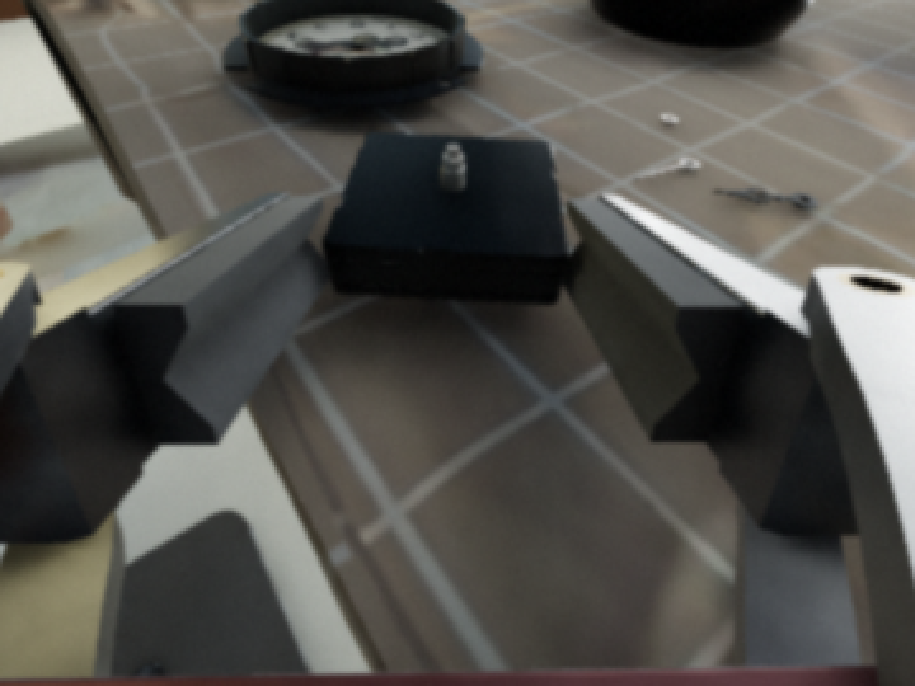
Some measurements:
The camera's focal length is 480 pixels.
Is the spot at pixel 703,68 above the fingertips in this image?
Yes.
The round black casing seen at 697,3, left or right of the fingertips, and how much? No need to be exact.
5 inches right.
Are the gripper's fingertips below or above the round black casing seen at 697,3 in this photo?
Below.
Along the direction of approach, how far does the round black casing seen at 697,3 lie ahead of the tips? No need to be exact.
Roughly 7 inches.
